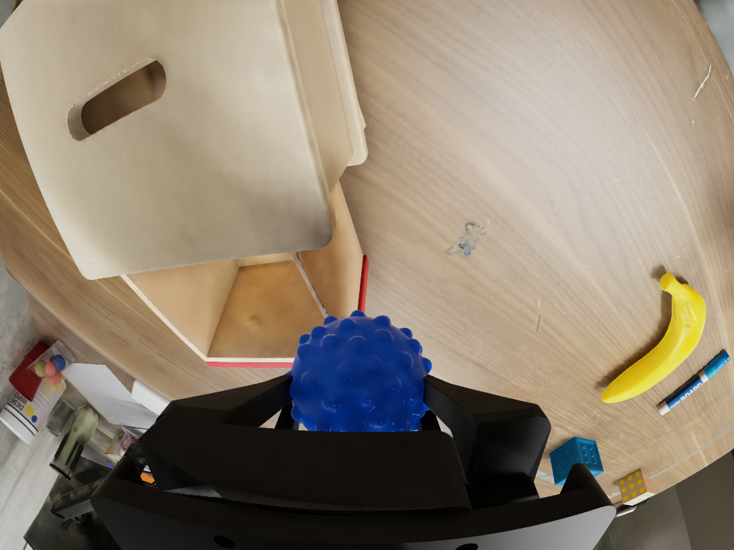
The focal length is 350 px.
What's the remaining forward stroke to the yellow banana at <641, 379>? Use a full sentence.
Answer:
The gripper's remaining advance to be level with the yellow banana at <641, 379> is 0.111 meters.
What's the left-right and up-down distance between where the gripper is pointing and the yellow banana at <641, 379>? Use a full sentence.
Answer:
To aim the arm at the yellow banana at <641, 379>, jog it 0.292 meters right and 0.090 meters down.
